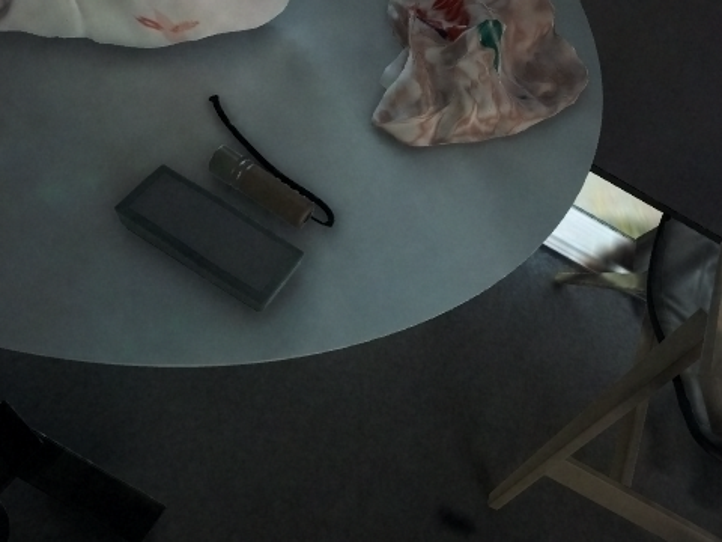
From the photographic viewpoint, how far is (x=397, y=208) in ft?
1.332

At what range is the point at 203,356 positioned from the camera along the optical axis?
0.306 meters

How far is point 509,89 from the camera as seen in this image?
0.495 meters

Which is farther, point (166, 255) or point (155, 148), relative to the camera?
point (155, 148)

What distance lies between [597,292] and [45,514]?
5.029ft

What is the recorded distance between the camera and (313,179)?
15.43 inches

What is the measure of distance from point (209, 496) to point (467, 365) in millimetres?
696

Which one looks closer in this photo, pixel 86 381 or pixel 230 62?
pixel 230 62

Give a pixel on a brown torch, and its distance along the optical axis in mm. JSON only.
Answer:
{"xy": [268, 190], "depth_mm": 346}

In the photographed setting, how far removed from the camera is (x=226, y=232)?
31.5cm

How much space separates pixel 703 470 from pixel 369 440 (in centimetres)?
98.6

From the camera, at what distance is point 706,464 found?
1277 mm

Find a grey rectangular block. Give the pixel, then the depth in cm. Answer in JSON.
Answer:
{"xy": [167, 204], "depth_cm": 31.1}

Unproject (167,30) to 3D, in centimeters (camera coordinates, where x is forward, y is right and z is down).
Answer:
(36.3, -16.2, -20.0)

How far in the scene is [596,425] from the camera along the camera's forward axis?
87.8 cm

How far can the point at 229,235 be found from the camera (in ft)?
1.032

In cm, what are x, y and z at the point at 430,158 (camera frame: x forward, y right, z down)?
(44.3, 6.9, -11.2)

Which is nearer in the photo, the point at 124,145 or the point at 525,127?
the point at 124,145

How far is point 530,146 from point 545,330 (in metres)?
0.943
